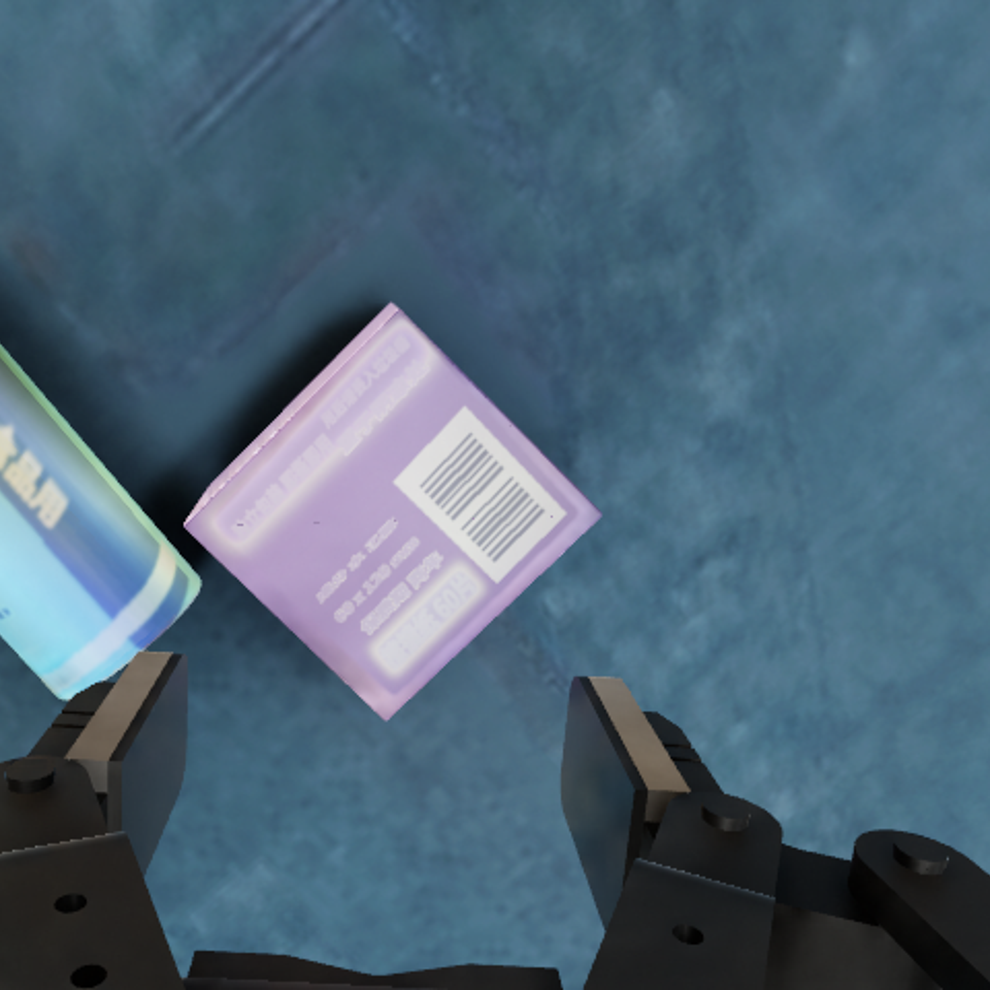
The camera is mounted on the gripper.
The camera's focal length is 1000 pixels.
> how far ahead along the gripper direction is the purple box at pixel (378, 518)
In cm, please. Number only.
8.1
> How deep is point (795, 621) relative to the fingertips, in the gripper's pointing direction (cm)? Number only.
12.9
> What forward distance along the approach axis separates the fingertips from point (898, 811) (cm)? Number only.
13.1
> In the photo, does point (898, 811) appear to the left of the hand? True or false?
false
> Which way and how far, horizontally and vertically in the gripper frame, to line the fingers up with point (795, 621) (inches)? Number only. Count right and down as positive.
(4.6, 1.1)
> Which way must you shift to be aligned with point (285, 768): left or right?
left
